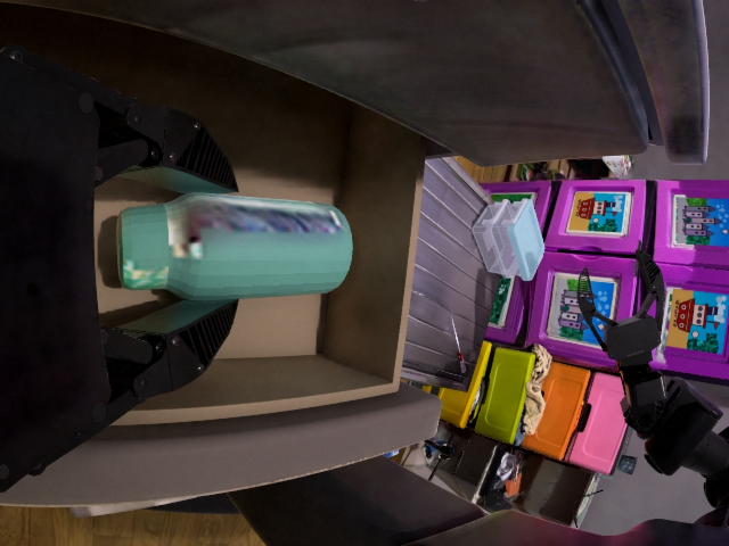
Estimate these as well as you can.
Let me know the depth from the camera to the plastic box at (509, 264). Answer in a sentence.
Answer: Measured from the camera, the plastic box at (509, 264) is 59.5 cm away.
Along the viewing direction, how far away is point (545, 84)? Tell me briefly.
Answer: The distance between the lens and point (545, 84) is 10.4 cm.
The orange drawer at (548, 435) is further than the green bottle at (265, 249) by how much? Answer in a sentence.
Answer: The front-to-back separation from the green bottle at (265, 249) back to the orange drawer at (548, 435) is 88.0 cm.
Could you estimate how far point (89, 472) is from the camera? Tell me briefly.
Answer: The camera sees point (89, 472) at a depth of 9.2 cm.
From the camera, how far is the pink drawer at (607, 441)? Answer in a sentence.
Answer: The pink drawer at (607, 441) appears at a camera distance of 90.7 cm.
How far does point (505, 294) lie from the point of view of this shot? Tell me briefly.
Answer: Point (505, 294) is at a depth of 132.6 cm.
